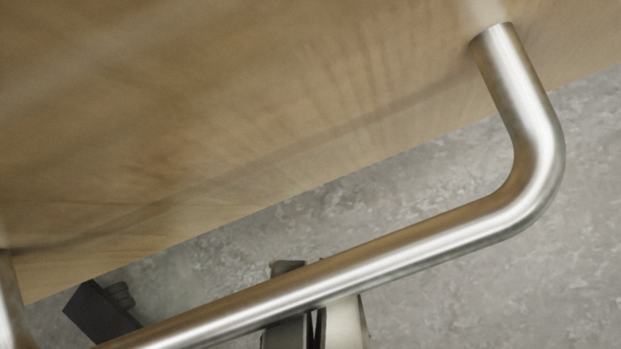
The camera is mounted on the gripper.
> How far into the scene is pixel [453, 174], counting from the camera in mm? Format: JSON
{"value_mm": 813}
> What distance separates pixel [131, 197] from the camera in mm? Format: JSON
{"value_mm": 95}
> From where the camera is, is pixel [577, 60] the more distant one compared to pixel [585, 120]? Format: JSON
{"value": false}
